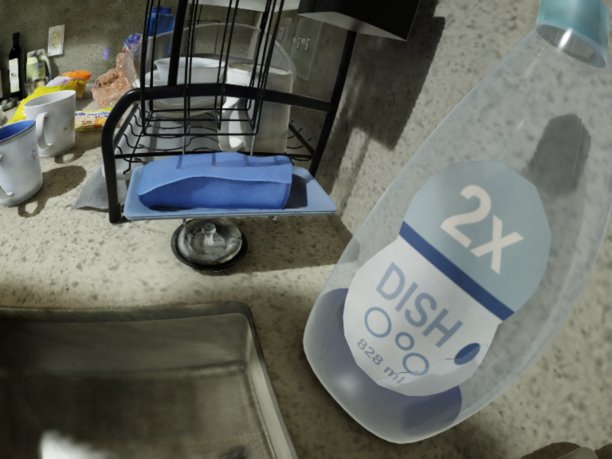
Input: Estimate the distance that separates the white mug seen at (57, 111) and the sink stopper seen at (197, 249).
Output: 36.5 centimeters.
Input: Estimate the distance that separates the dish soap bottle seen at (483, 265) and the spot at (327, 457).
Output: 16.1 centimeters.
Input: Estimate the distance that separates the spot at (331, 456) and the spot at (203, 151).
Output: 28.9 centimeters.
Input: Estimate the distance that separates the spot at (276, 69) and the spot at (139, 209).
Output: 23.5 centimeters.
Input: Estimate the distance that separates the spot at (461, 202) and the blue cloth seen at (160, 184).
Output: 19.0 centimeters.
